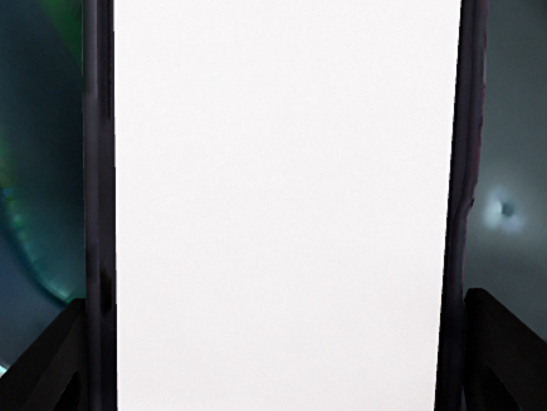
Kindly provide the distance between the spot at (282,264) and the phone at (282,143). 1.0 inches
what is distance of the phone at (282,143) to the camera 4.7 inches
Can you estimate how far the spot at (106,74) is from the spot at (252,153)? 1.3 inches
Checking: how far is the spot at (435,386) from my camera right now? 4.9 inches
